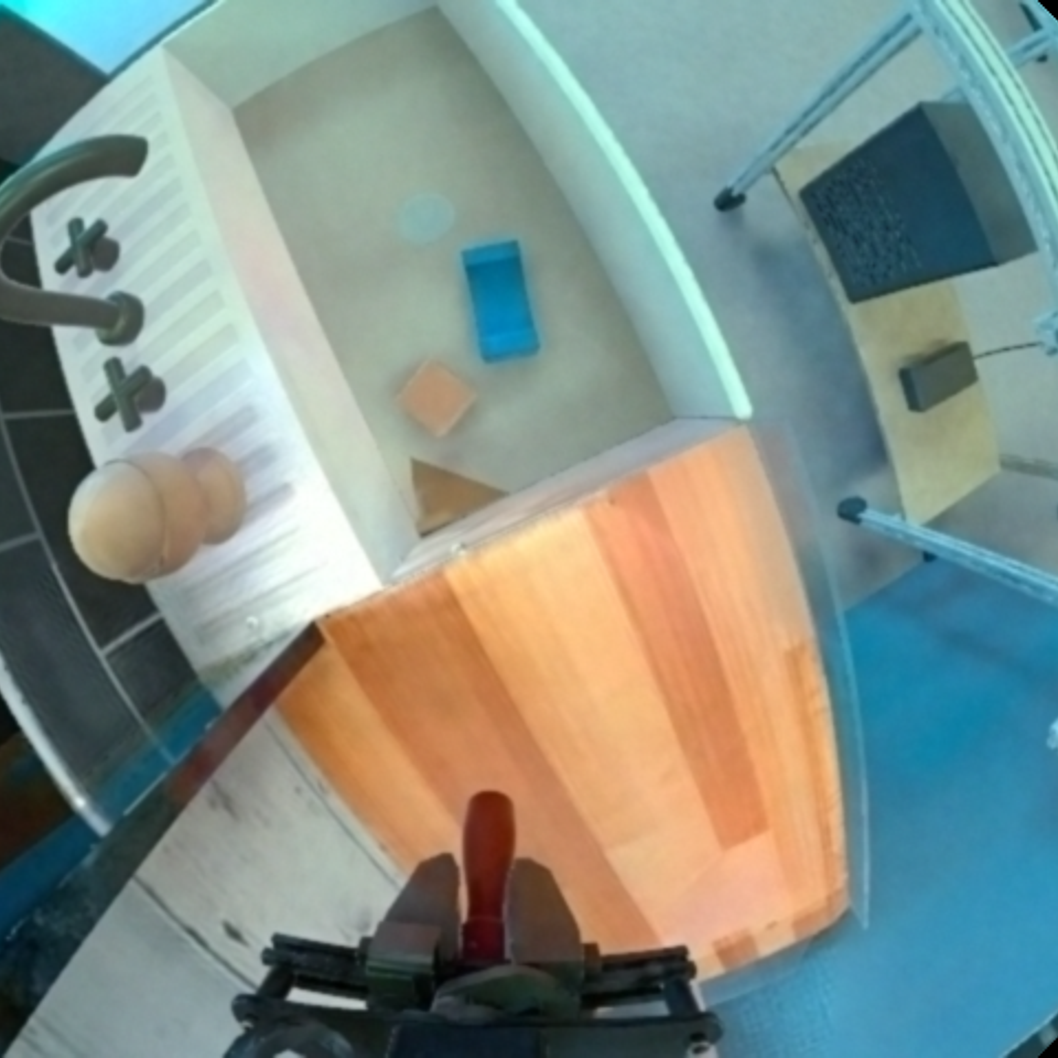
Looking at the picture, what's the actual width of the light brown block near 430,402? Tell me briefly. Probably around 33 mm.
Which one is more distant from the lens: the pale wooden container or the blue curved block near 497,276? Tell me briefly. The blue curved block sits farther back.
